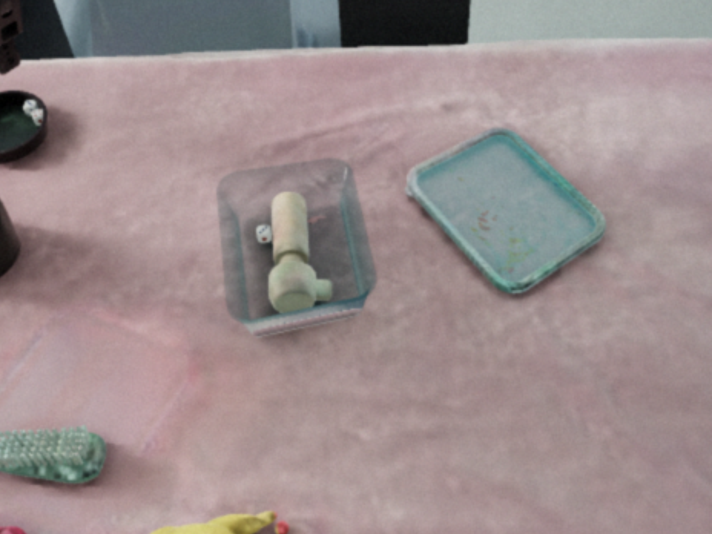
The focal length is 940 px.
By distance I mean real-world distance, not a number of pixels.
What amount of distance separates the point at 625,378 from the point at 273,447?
0.260m

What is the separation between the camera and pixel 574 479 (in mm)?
650

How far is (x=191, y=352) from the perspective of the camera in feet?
2.366

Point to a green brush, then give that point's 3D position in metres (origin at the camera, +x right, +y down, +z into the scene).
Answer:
(56, 453), at (-0.206, 0.128, 0.649)

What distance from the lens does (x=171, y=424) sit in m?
0.687

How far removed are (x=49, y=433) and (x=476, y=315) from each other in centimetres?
32.6

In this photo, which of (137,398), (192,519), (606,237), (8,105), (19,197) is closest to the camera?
(192,519)

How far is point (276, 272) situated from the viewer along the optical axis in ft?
2.358

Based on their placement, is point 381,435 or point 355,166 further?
point 355,166

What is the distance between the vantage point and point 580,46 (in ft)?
2.975

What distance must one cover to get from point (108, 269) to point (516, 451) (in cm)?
35.7

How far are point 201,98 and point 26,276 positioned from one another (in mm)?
239

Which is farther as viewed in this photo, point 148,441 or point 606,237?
point 606,237

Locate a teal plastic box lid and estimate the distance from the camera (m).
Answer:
[527, 224], 0.774 m

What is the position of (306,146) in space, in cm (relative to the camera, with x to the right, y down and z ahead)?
(-4.5, -10.9, 84.5)

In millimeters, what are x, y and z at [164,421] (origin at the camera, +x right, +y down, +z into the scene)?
(-139, 112, 688)

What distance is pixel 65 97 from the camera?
896mm

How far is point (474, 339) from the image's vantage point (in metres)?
0.719

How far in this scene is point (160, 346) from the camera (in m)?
0.727
